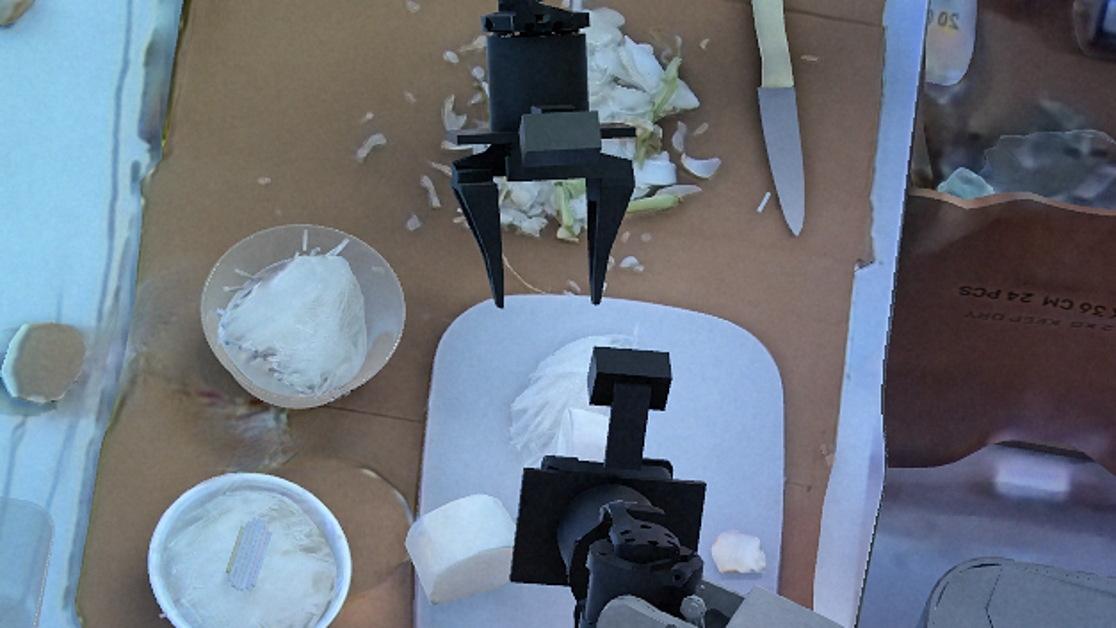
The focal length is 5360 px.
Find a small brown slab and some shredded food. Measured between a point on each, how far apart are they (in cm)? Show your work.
Small brown slab: at (34, 376), depth ≈ 313.2 cm
Shredded food: at (209, 541), depth ≈ 305.2 cm
Offset in the image plane ≈ 14.4 cm
Depth offset = 313.2 - 305.2 = 8.0 cm
Straight-line distance = √(offset in the image plane² + depth offset²) = √(14.4² + 8.0²) = 16.5 cm
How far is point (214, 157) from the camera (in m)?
3.22
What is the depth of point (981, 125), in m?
4.14
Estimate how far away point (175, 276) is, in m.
3.18
